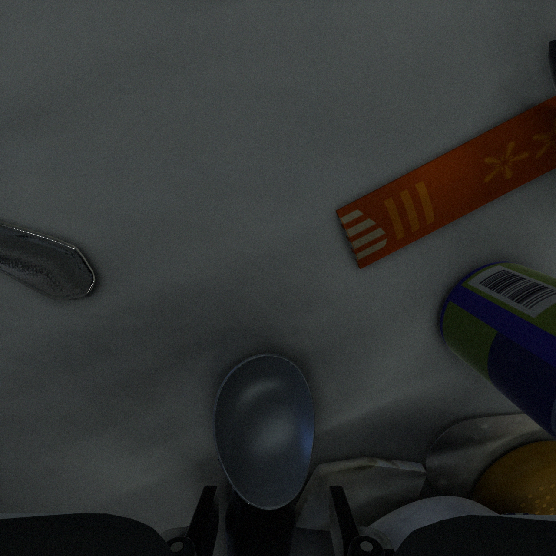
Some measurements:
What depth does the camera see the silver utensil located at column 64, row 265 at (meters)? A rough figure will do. 0.12 m
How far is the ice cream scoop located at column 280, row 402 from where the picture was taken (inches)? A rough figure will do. 6 in
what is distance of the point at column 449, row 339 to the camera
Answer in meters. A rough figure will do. 0.15 m
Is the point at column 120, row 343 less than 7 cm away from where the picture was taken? No
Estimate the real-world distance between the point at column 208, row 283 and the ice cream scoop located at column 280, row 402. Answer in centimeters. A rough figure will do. 7 cm
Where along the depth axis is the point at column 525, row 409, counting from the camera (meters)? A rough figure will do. 0.12 m
